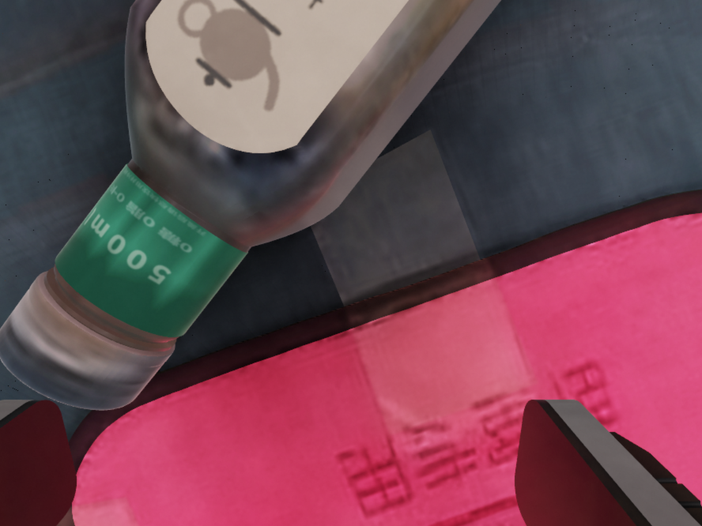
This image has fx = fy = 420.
- point (652, 277) lateral offset relative to the gripper: 0.115 m to the right
- gripper-frame in-plane end effector move to point (326, 475): 0.000 m to the right, 0.058 m down
- fingers-to-point (652, 277) vertical offset, tool frame: 0.010 m up
